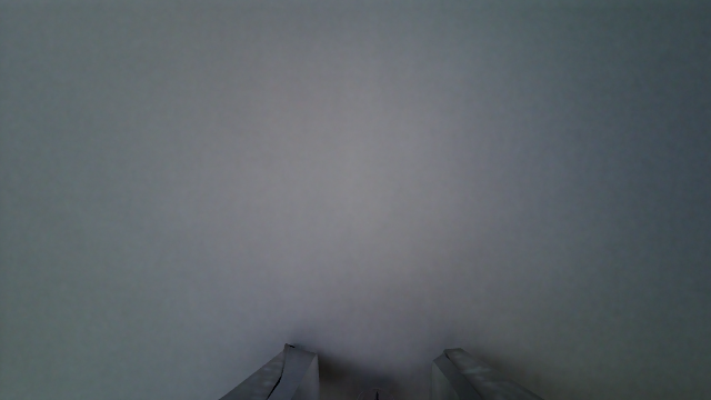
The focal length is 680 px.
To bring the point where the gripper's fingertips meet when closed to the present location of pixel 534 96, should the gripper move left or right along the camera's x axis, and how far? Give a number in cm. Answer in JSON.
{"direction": "right", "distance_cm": 1.8}

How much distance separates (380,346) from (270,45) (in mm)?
51

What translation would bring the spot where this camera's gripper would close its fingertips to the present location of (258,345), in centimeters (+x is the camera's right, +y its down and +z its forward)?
(-1.7, 0.1, 0.3)

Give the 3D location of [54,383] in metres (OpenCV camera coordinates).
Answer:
(-0.048, 0.029, 0.108)

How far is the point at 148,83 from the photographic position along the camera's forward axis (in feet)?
0.243

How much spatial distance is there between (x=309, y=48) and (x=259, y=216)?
2.4 cm

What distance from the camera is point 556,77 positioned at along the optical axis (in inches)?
2.88

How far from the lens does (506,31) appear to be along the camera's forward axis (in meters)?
0.070

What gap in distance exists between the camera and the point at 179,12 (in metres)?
0.069

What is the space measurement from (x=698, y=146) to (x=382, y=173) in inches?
1.45

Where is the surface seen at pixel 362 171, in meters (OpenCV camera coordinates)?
(0.001, -0.003, 0.081)

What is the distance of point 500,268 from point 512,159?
0.018 m

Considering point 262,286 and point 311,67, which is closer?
point 311,67

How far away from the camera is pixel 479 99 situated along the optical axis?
7.5 centimetres

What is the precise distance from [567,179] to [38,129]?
6.2cm

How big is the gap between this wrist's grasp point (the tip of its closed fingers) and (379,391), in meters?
0.011

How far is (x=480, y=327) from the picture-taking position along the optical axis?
0.325 ft

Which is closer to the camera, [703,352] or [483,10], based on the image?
[483,10]

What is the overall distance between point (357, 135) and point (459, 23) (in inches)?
0.68

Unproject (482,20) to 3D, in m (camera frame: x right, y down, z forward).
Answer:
(0.013, -0.018, 0.069)

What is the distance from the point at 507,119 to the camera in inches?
3.01

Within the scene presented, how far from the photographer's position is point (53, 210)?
0.085m

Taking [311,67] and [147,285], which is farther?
[147,285]

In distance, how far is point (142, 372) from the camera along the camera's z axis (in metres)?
0.106
